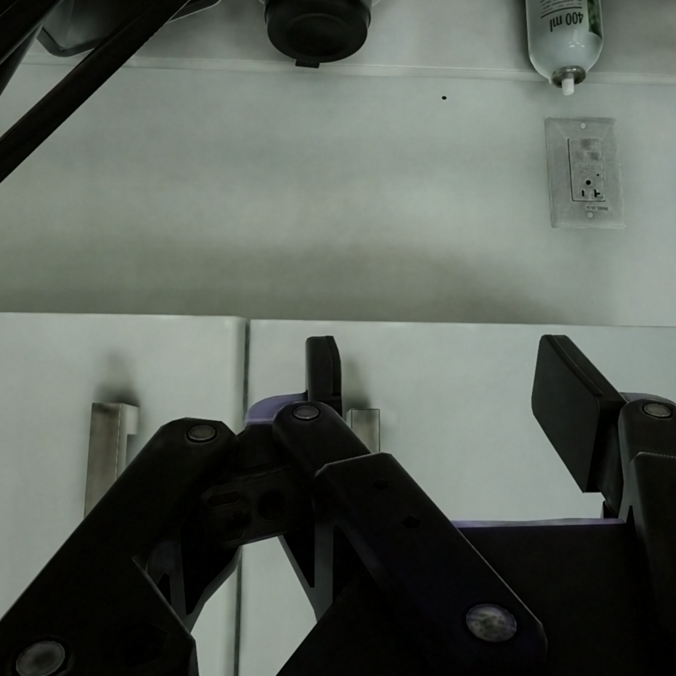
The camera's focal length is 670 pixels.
Say the depth of the bottle at (550, 40). Approximately 63.0 cm
how far away is point (214, 565) from the camera in this shot Approximately 11.9 cm
What depth does the camera see point (245, 239) at? Approximately 66.1 cm
distance point (657, 541) and the bottle at (550, 40) Approximately 64.4 cm
